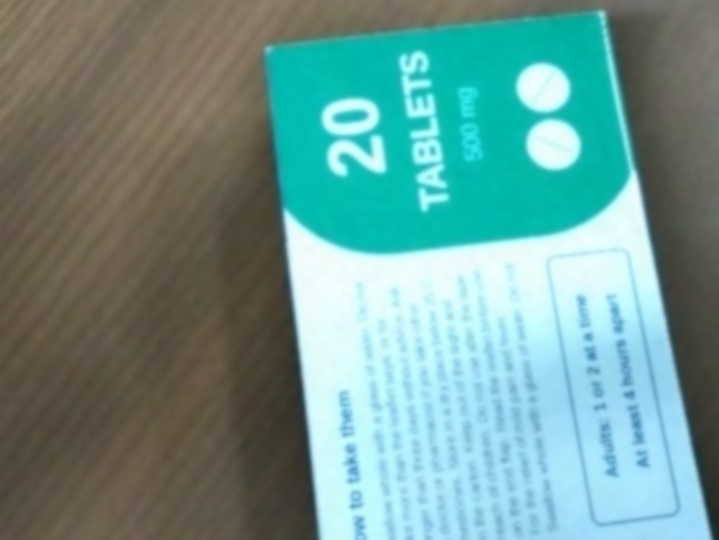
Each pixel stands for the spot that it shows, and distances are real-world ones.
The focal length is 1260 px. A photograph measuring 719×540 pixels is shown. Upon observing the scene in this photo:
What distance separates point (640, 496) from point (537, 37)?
0.067m

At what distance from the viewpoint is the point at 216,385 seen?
0.194 metres

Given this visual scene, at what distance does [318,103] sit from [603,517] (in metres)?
0.069

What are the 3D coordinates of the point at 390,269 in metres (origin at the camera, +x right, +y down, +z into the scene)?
(0.004, 0.000, 0.173)

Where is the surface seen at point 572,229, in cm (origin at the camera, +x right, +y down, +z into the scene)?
(2.9, -0.6, 17.3)

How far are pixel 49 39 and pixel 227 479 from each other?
0.261ft

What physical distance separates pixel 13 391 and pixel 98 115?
0.046m

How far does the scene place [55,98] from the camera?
20.9cm

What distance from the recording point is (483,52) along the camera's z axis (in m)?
0.182

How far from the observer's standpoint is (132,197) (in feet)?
0.667

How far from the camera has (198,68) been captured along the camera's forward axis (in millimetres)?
210

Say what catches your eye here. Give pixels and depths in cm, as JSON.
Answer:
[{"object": "white box", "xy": [479, 293], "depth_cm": 17.1}]

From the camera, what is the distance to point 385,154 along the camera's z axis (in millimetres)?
178

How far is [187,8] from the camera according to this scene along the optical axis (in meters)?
0.213

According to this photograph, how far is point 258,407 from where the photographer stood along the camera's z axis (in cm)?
19.2
